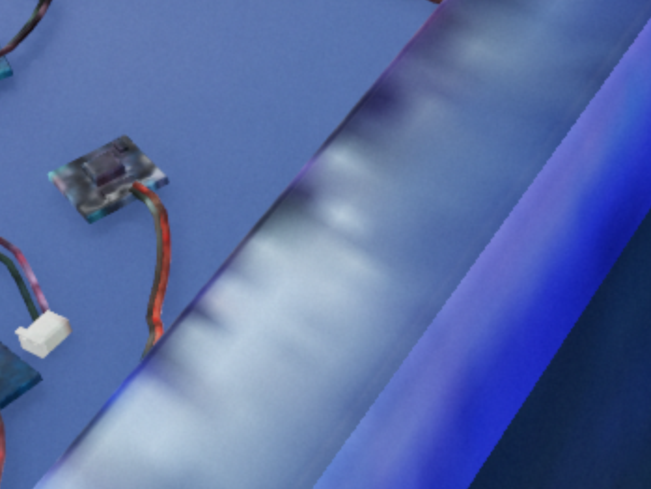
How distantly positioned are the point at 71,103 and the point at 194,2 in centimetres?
2.3

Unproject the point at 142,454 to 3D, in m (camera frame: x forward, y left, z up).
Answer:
(0.068, 0.007, -0.008)

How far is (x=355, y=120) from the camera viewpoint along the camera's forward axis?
0.082 meters

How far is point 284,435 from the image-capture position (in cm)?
6.8

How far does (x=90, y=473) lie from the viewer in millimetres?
68

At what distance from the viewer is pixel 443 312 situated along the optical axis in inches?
2.87

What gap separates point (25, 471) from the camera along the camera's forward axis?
164mm

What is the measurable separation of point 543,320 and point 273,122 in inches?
4.67

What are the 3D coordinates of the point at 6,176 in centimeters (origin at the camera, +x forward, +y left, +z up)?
(19.8, 3.6, 0.8)

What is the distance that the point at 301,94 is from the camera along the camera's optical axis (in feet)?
0.662

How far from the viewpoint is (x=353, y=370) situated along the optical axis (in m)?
0.070

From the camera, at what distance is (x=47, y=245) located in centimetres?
18.8

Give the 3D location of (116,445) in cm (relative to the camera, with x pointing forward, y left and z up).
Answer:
(6.9, 0.8, -0.8)

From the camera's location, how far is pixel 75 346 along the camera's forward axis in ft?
0.578
